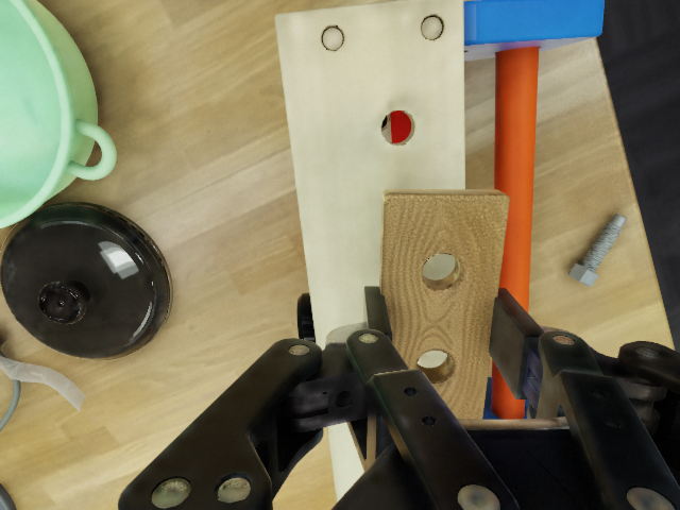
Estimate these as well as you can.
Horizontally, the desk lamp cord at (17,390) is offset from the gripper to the left.
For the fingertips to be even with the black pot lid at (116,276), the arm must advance 14 cm.
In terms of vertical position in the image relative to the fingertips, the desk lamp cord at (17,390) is further down.
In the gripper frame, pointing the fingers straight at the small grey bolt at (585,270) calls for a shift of 13 cm right and 3 cm down.
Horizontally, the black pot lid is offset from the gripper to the left.
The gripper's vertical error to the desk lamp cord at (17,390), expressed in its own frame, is 14 cm down.
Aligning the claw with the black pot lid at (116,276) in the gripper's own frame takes 19 cm left and 4 cm down.
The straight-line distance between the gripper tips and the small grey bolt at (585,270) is 20 cm.
